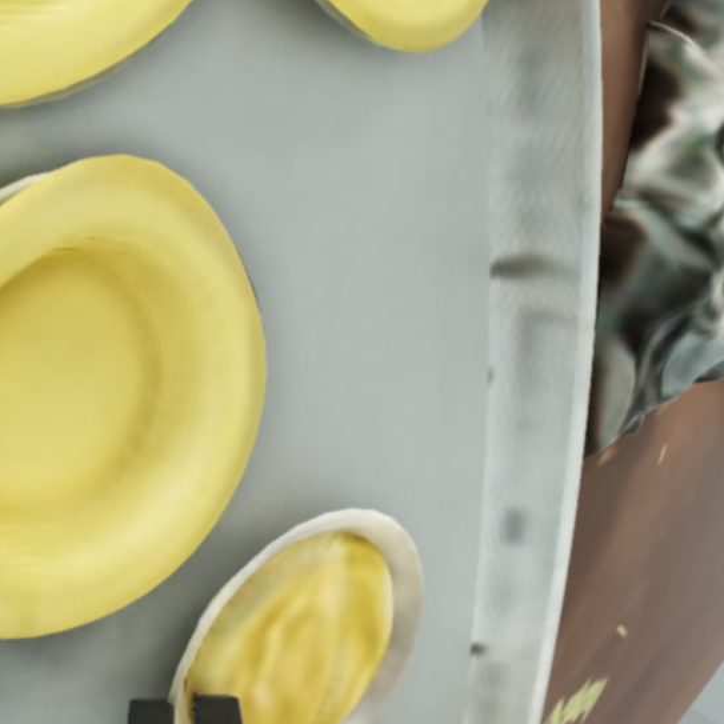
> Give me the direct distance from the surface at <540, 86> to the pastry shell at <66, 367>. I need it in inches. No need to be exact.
5 inches
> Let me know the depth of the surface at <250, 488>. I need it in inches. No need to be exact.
7 inches
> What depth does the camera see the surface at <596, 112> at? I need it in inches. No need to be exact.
8 inches
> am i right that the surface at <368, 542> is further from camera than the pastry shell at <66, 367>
Yes
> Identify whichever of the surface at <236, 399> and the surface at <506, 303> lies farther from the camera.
The surface at <506, 303>
